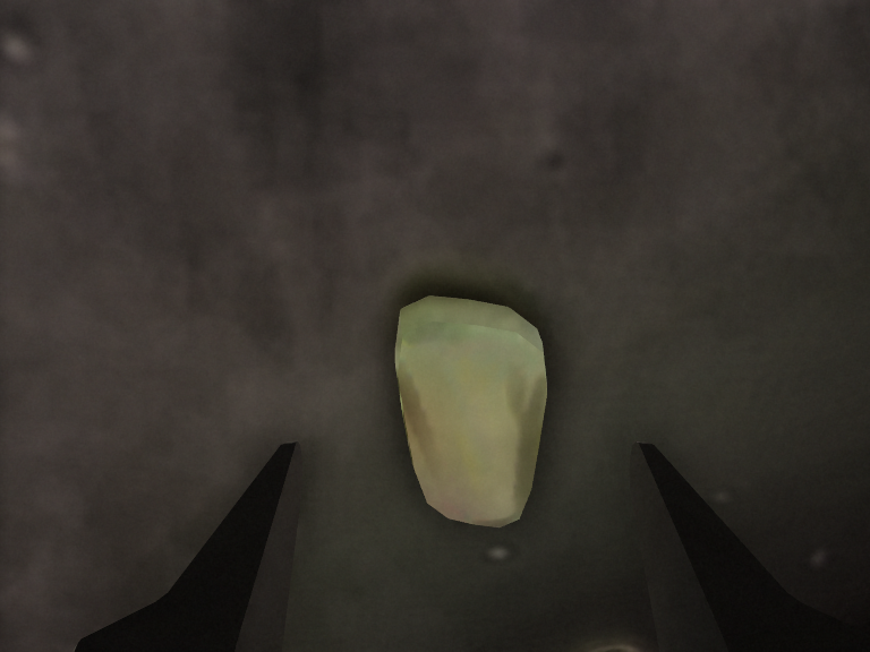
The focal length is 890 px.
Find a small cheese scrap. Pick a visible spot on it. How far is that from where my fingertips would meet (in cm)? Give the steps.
Where the fingertips would meet: at (465, 443), depth ≈ 10.3 cm
Small cheese scrap: at (470, 471), depth ≈ 11.3 cm
Ahead = object depth - fingertip depth = 11.3 - 10.3 = 1.0 cm
Right of the fingertips ≈ 0.1 cm
Down from the fingertips ≈ 0.5 cm
Total distance = sqrt(ahead^2 + right^2 + down^2) = sqrt(1.0^2 + 0.1^2 + 0.5^2) = 1.1 cm
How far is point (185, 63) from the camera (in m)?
0.085
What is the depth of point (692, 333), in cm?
11.2
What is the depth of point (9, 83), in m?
0.085
